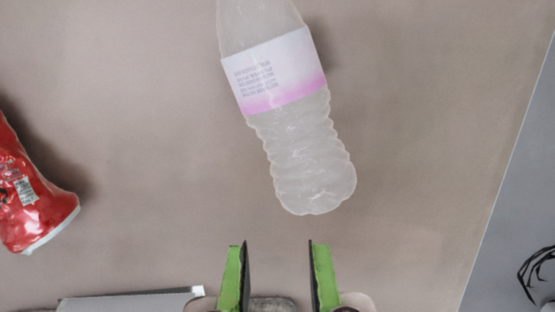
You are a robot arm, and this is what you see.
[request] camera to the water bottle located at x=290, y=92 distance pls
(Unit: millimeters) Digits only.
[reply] 215
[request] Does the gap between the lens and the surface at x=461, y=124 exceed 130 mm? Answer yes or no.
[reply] yes
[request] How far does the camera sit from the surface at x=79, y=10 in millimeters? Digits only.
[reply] 252
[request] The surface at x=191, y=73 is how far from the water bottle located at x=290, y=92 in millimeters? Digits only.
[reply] 88
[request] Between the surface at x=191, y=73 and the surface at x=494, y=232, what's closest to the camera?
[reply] surface at x=191, y=73
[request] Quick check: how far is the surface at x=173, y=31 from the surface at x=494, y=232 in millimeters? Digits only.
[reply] 1384
